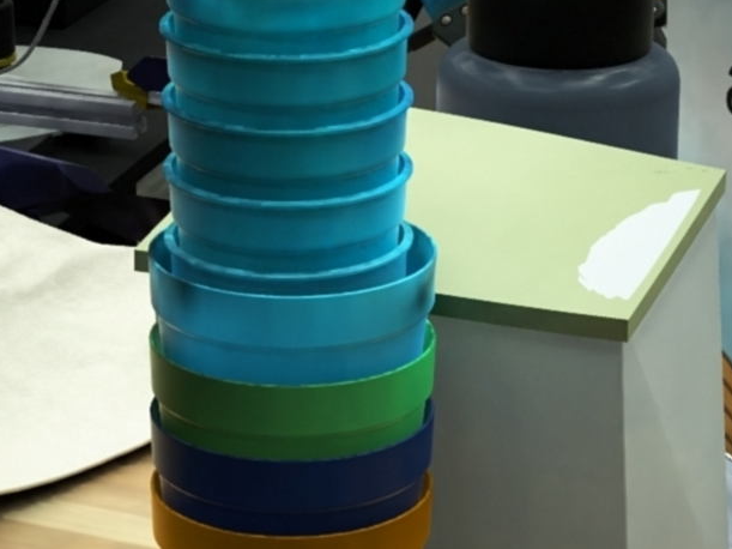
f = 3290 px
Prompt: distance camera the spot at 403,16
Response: 38.6 in

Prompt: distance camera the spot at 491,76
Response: 46.6 in

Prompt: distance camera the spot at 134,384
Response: 59.7 in

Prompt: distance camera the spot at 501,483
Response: 41.4 in

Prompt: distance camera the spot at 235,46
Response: 37.3 in

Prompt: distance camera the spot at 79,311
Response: 63.4 in

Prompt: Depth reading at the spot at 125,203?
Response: 79.2 in

